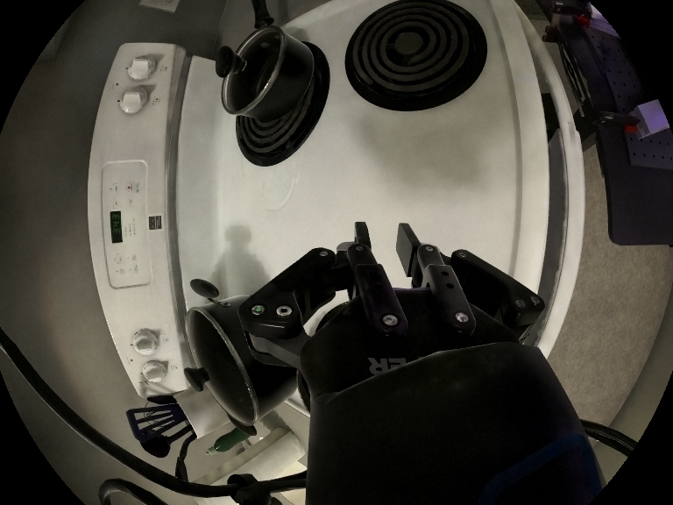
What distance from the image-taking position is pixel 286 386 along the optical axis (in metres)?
0.349

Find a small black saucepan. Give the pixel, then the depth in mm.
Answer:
(275, 98), 276 mm

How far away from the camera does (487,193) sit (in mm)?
208

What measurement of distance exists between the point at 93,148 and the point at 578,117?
3.673ft

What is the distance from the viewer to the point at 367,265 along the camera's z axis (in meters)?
0.104

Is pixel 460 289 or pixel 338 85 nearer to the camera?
pixel 460 289

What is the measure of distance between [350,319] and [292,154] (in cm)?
32.2

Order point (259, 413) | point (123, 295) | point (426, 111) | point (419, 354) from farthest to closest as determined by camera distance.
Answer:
point (123, 295) > point (259, 413) > point (426, 111) > point (419, 354)

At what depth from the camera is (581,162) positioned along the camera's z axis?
178mm

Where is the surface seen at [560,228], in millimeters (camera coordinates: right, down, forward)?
(288, -31, 222)

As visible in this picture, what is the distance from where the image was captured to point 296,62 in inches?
9.94

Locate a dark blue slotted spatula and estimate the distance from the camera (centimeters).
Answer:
[180,417], 39.0 centimeters

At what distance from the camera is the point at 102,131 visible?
257mm

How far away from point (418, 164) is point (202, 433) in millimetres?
669

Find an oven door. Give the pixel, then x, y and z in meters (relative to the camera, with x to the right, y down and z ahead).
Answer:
(573, 247), at (0.290, -0.006, 0.201)

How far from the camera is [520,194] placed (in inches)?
7.27

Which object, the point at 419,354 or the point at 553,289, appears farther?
the point at 553,289

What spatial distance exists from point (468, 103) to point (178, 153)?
49.7 centimetres

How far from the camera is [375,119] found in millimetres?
264

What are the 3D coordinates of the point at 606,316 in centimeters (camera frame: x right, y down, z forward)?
(126.3, 29.7, 61.1)
